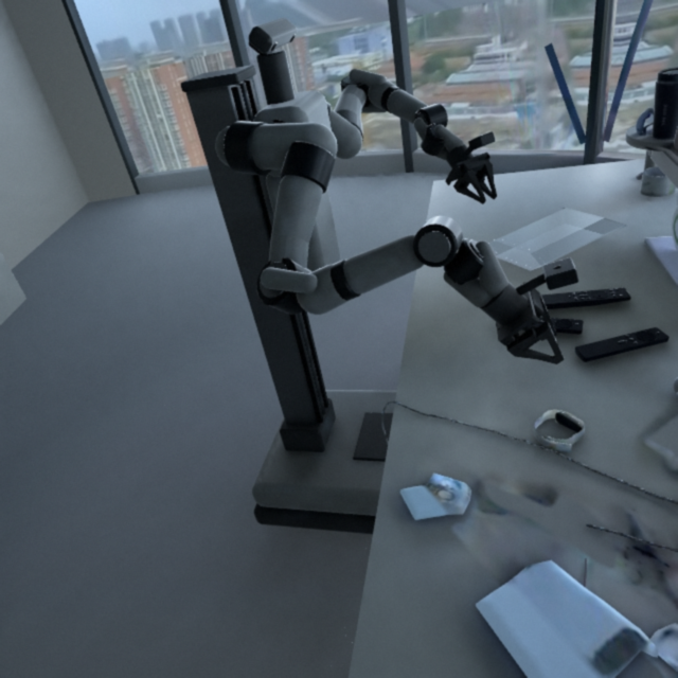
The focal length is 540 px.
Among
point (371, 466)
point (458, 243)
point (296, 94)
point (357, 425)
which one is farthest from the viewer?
point (357, 425)

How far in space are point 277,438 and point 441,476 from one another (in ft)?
3.335

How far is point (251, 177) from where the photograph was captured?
1.184m

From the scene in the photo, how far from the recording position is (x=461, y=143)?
4.151 feet

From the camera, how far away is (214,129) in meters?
1.139

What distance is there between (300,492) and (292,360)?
1.218ft

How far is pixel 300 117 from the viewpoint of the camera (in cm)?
104.6

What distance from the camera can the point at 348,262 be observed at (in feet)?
2.773

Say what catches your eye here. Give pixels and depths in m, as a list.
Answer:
- black remote control (559, 298): 1.057 m
- wristband (575, 426): 0.781 m

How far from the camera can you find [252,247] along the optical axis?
128.4 cm

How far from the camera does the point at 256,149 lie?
3.270ft

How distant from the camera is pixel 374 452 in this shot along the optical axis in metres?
1.561

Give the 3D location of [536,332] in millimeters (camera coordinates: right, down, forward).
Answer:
(288, -10, 788)

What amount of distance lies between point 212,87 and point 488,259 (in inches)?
26.85

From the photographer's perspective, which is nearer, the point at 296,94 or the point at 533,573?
the point at 533,573

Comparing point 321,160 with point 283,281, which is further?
point 321,160

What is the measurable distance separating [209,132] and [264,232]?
241mm

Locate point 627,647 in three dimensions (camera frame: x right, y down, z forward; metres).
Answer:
(0.279, 0.299, 0.522)
